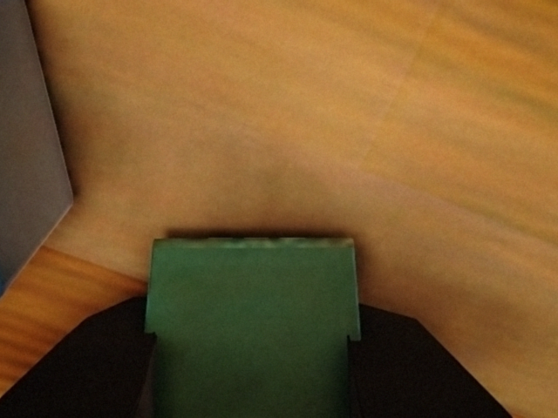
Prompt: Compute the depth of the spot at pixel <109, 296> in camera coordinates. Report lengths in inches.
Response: approx. 3.8 in

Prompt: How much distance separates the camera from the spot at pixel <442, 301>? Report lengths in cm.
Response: approx. 9.7 cm

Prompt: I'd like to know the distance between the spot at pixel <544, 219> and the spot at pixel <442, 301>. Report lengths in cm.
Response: approx. 2.0 cm

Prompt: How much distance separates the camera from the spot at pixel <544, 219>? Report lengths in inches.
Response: approx. 3.6 in

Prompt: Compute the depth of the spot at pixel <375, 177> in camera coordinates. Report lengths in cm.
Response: approx. 8.9 cm

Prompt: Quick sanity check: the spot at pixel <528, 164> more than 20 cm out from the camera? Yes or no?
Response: no

